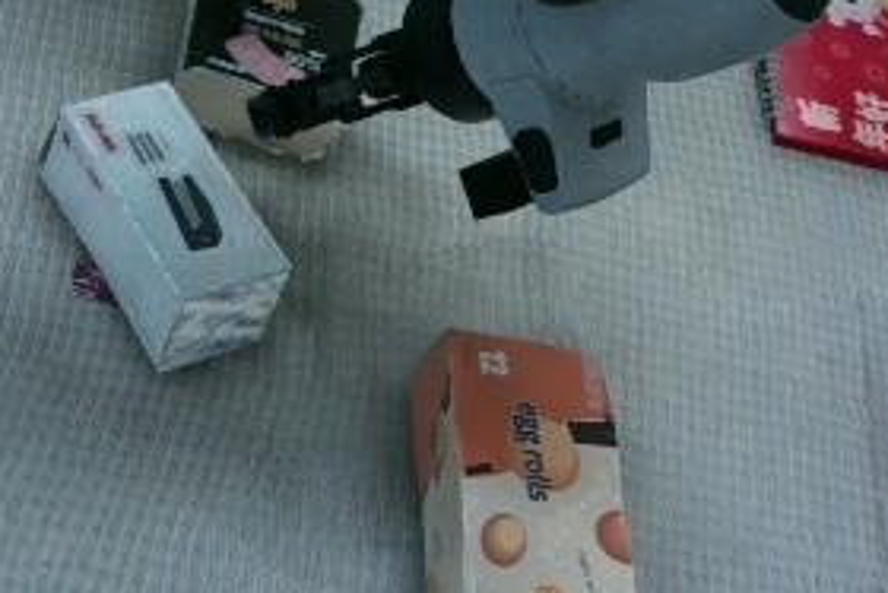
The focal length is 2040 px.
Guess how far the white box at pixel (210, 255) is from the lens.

97.9 cm

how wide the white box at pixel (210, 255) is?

8.1 cm

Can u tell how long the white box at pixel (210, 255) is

14.3 cm

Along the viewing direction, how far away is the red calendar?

133.0 cm

